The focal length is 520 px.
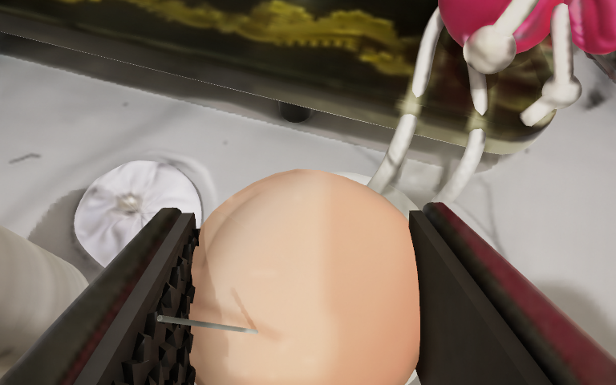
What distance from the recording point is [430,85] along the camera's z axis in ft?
0.51

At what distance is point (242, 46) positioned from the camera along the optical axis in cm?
16.0

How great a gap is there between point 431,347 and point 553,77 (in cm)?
10.1

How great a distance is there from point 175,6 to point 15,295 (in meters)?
0.10

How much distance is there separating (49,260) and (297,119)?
116 mm

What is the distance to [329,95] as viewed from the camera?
0.515 ft

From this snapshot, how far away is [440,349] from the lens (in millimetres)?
69

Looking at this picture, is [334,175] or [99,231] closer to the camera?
[334,175]

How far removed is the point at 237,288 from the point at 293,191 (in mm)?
18

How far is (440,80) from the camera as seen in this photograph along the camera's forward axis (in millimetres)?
156

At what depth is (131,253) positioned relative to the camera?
67 millimetres

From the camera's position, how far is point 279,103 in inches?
8.94

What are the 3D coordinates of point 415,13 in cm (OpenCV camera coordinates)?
(3.4, -5.7, 16.6)

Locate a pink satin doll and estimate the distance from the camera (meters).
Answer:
[497,38], 0.129 meters

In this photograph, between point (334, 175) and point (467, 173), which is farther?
point (467, 173)

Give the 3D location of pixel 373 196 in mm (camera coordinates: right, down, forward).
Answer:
(11, 1, 88)

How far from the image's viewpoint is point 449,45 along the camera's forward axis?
0.527 ft
